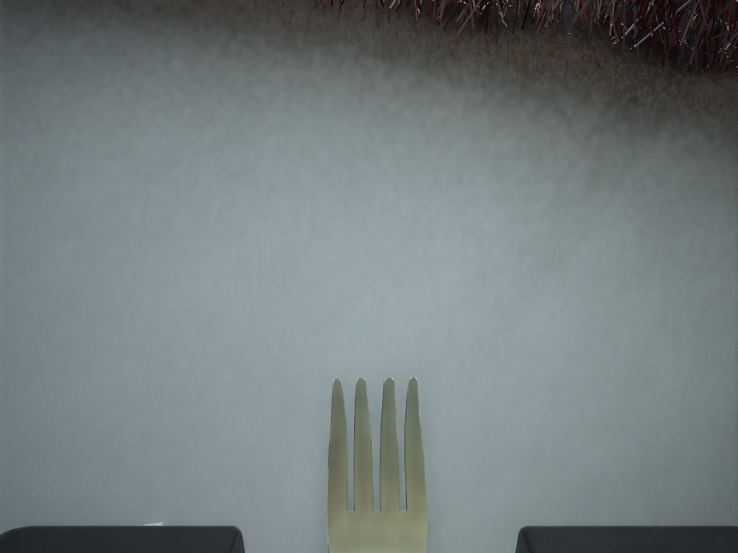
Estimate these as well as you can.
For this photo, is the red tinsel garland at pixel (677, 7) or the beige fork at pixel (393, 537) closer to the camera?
the beige fork
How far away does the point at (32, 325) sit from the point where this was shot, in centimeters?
22.5 cm
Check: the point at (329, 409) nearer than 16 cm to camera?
no
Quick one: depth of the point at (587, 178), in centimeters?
23.4 cm
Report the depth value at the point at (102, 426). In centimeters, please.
21.3 cm
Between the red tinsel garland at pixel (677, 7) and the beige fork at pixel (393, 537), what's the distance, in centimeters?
20.9 cm
